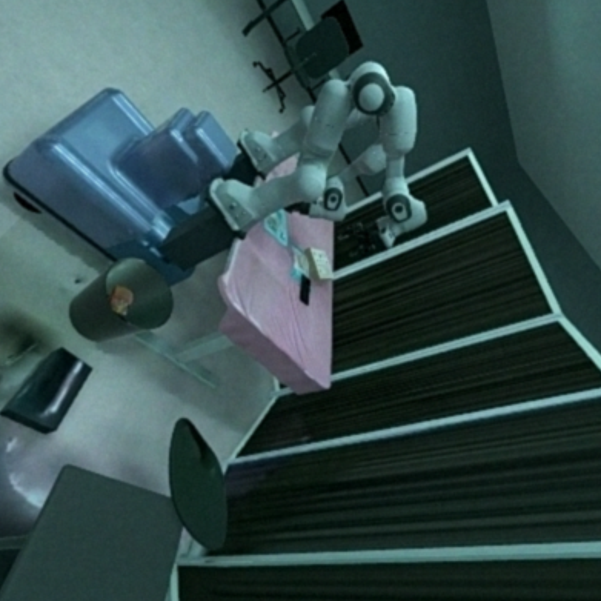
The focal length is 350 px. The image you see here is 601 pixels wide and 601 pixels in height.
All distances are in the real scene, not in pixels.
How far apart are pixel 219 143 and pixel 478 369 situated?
4.850 ft

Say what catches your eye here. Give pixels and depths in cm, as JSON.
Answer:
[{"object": "bin", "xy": [123, 291], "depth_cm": 146.6}, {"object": "glossy black container", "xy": [45, 406], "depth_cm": 121.2}, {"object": "dark furniture", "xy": [91, 578], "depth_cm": 86.1}]

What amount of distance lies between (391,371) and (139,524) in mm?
1367

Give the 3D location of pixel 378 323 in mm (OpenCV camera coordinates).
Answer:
(486, 140, 2129)

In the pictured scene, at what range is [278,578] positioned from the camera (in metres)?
1.16

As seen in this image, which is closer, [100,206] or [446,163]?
[100,206]

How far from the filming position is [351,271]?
90.67 inches

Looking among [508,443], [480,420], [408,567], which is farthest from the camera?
[480,420]

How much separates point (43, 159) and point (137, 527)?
3.943ft

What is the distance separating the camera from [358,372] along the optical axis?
2092 millimetres

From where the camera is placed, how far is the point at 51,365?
50.02 inches

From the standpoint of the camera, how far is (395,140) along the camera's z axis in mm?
1065

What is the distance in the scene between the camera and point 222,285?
46.47 inches

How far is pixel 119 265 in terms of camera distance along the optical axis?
143.5 centimetres

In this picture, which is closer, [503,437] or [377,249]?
[503,437]

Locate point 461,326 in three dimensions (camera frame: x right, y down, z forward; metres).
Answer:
(0.884, 0.141, 1.876)

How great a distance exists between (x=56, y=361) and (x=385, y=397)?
1.39 m

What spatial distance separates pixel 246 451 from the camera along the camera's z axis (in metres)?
1.86
